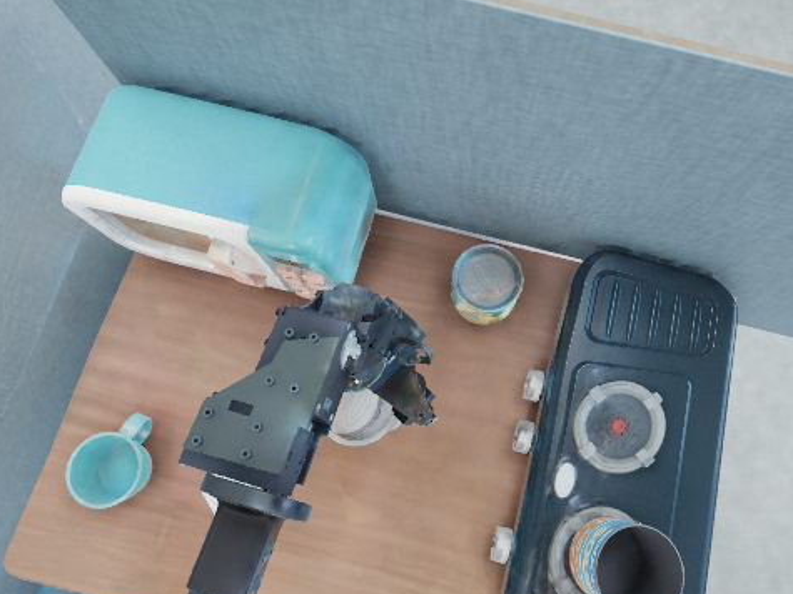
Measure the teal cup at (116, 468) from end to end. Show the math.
Actual size ≈ 5.9 cm
Opposite edges: (98, 433), (131, 497)
Size in pixels = sqrt((131 - 98)^2 + (497 - 433)^2) = 72 px
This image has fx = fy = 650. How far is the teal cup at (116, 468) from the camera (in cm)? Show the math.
Distance = focal length * actual size / size in pixels = 650 * 5.9 / 72 = 53.3 cm
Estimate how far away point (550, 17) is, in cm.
35.4
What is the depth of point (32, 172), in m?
0.662
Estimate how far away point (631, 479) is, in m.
0.552
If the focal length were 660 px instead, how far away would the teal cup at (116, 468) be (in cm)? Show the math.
Distance = focal length * actual size / size in pixels = 660 * 5.9 / 72 = 54.1 cm
